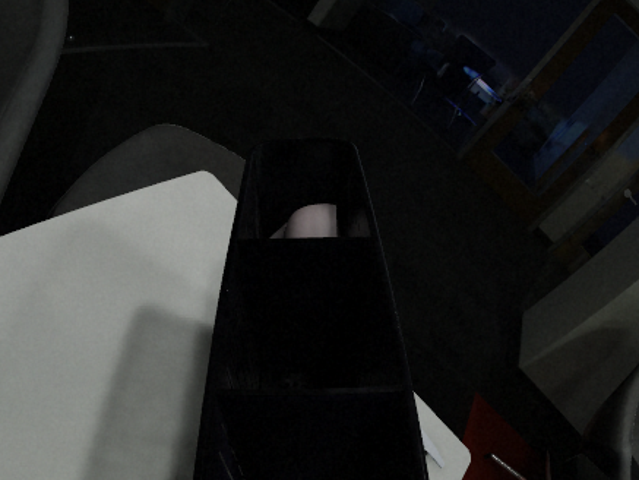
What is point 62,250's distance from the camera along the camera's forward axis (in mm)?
299

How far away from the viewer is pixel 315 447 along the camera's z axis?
14.4cm

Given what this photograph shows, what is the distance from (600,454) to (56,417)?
52.28 inches

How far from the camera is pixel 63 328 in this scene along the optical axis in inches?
10.31

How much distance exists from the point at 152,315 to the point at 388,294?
0.226 metres

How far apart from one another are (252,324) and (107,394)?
0.433 feet

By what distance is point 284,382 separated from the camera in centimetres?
23.0

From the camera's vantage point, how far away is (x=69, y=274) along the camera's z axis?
0.291m

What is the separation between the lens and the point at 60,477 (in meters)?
0.198

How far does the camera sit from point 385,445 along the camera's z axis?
143 millimetres

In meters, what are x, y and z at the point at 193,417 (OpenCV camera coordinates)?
(-0.087, 0.125, 0.279)

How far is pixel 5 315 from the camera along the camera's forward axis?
23.8 centimetres

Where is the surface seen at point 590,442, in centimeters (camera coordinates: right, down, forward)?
(82.5, 60.0, 103.6)

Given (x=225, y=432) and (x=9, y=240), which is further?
(x=9, y=240)

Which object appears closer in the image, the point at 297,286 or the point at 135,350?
the point at 297,286

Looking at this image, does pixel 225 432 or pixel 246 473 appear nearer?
pixel 225 432

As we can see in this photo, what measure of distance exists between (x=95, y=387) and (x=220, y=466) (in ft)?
0.593

